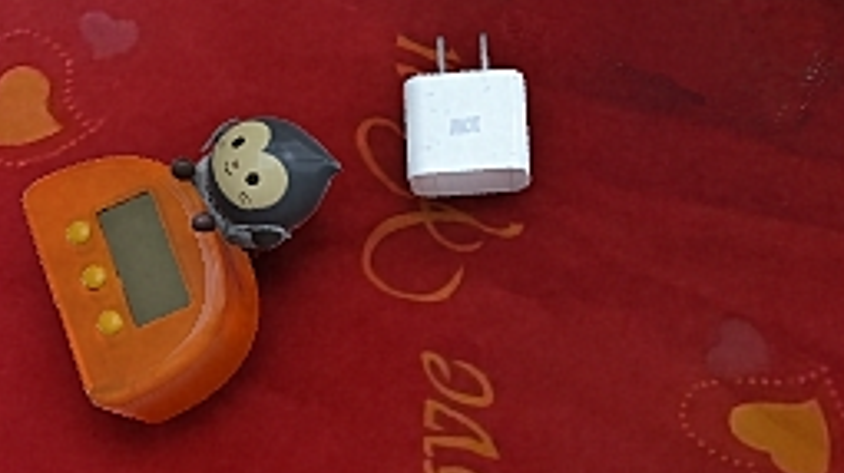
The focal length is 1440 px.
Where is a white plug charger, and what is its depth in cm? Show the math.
Pixel: (458, 153)
Endpoints: (407, 117), (525, 111)
Span in pixels = sqrt((525 - 407)**2 + (117 - 111)**2) = 118 px
Actual span ~ 3.4 cm
Depth = focal length * actual span / span in pixels = 1440 * 3.4 / 118 = 41.5 cm
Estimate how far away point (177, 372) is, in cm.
37.5
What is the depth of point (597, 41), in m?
0.435
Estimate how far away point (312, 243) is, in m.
0.422
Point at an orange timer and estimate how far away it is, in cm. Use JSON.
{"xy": [147, 335], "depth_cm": 37.6}
